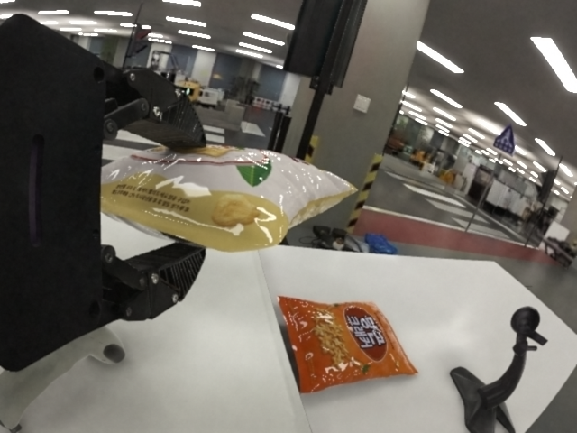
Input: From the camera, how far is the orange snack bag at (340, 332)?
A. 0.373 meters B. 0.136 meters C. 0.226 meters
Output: A
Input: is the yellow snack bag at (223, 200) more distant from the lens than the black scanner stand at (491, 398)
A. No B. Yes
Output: A
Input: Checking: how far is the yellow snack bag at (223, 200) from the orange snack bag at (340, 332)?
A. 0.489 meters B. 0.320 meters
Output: B
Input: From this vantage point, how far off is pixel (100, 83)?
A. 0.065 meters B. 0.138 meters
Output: A
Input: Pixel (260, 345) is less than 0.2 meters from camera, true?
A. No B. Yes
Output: A
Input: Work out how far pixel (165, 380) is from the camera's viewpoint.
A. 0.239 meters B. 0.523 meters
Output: A
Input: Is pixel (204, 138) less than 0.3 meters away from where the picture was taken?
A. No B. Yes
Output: B
